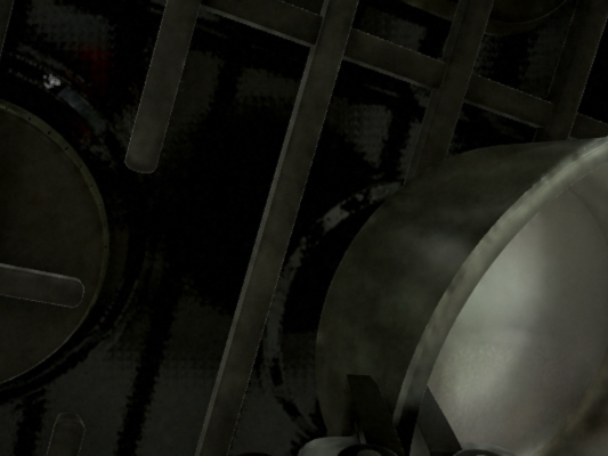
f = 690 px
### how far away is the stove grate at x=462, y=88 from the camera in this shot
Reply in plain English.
Approximately 9.7 inches.

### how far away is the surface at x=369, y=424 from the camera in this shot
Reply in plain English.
Approximately 5.4 inches.

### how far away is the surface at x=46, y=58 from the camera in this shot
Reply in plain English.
Approximately 10.1 inches.

